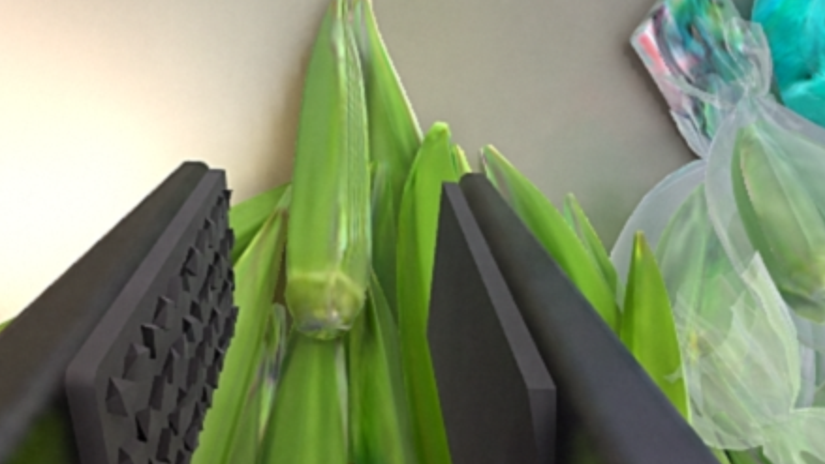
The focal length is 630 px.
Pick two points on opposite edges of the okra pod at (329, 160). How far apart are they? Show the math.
True size ≈ 2.3 cm
Endpoints: (293, 159), (370, 162)
Size in pixels = √((370 − 293)² + (162 − 159)²) = 77 px
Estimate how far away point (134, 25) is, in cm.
18.9
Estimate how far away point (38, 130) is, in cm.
16.7
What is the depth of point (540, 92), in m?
0.29
